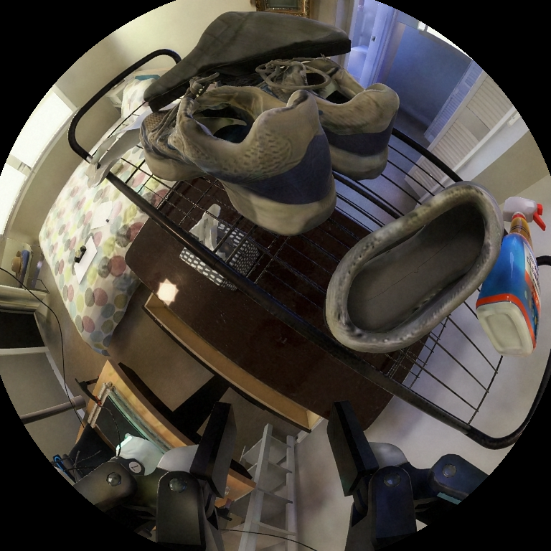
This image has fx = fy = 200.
the flat white rectangular sheet @ (78, 269) distance to camera:
94.3 cm
the spray cleaner bottle @ (498, 318) distance to camera:
11.4 cm
the white paper sheet @ (99, 219) distance to camera:
98.6 cm
point (286, 156) distance to camera:
9.9 cm
point (299, 320) distance to camera:
16.3 cm
the grey slipper @ (417, 275) distance to camera:
15.3 cm
